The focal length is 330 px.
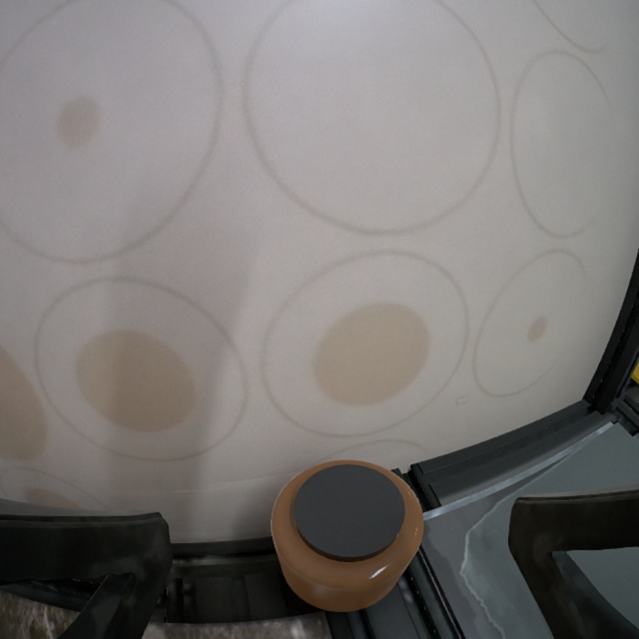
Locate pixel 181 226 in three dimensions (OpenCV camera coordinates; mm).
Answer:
(-48, -33, 105)

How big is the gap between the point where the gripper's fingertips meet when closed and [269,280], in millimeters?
93

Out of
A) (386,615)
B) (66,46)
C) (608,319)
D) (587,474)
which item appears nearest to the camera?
(66,46)

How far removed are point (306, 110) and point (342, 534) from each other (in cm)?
15.0

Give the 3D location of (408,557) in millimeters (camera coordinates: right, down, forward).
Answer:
(34, 90, 98)

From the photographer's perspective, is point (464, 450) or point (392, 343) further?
point (464, 450)

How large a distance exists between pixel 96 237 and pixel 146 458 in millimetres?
118

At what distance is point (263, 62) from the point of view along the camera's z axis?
0.084 m

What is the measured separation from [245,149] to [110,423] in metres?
0.140

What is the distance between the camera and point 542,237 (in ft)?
0.459

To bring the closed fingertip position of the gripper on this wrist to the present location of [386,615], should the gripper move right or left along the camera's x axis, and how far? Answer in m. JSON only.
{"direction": "right", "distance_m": 0.028}

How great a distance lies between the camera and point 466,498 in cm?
16.8

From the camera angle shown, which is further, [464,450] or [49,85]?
[464,450]

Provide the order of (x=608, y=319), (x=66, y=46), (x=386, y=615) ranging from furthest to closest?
(x=608, y=319)
(x=386, y=615)
(x=66, y=46)

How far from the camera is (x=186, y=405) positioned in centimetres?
13.9

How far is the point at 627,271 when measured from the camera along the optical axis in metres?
0.175

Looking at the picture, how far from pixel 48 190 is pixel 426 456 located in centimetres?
25.0

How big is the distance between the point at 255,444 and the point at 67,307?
0.112 metres

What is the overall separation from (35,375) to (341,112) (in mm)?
175

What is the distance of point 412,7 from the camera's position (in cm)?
8.0

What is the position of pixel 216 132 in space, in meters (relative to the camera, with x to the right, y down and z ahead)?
(-0.034, -0.062, 0.093)

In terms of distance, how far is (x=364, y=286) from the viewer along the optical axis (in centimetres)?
13.1

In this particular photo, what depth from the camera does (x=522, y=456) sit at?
0.632ft

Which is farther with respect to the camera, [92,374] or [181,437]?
[181,437]

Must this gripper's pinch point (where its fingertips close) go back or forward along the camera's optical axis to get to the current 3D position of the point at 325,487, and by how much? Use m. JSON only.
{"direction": "forward", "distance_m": 0.062}

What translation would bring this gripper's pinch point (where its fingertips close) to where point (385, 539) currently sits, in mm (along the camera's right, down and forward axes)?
(19, 30, 40)

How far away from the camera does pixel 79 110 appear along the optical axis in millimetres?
75
